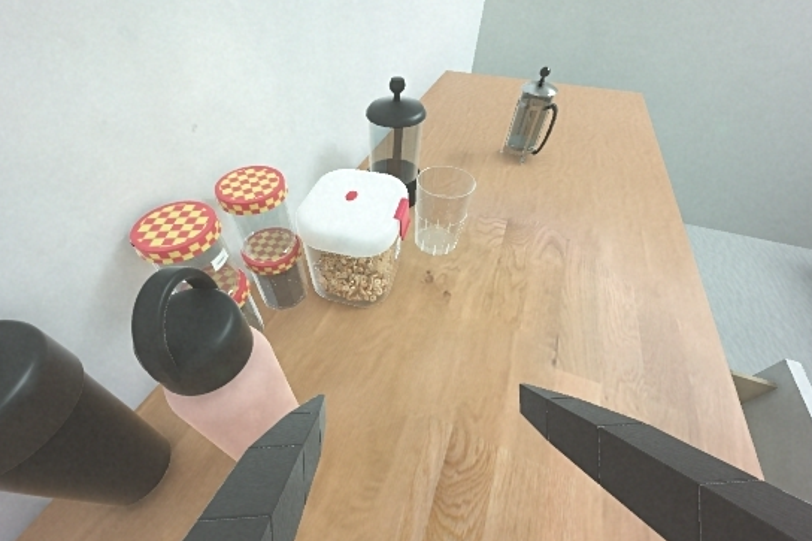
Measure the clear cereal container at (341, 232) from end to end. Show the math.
Real span ≈ 19.4 cm
Edges: (332, 300), (364, 170)
Span in the image = sqrt((364 - 332)^2 + (300 - 170)^2) = 134 px
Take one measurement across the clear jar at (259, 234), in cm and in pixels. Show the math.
Real span ≈ 6.6 cm
Edges: (237, 240), (292, 227)
Span in the image = sqrt((292 - 237)^2 + (240 - 227)^2) = 57 px
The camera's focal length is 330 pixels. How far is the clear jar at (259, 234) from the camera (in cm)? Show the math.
Distance from the camera = focal length * real span / span in the image = 330 * 6.6 / 57 = 38.2 cm
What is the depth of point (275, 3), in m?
0.403
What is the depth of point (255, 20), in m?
0.384
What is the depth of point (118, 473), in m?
0.282
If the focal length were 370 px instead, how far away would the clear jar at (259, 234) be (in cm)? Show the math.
Distance from the camera = focal length * real span / span in the image = 370 * 6.6 / 57 = 42.8 cm
